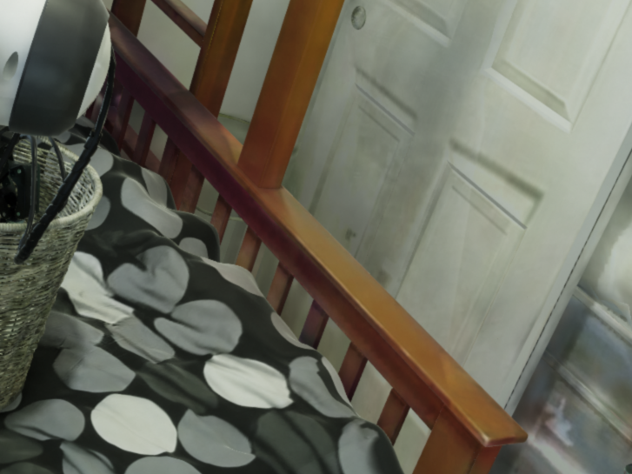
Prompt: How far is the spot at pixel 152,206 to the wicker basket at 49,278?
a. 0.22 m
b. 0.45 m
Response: b.

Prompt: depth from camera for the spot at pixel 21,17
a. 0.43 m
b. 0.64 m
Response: b.

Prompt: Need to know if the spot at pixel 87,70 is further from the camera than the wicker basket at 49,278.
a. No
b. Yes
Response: a.

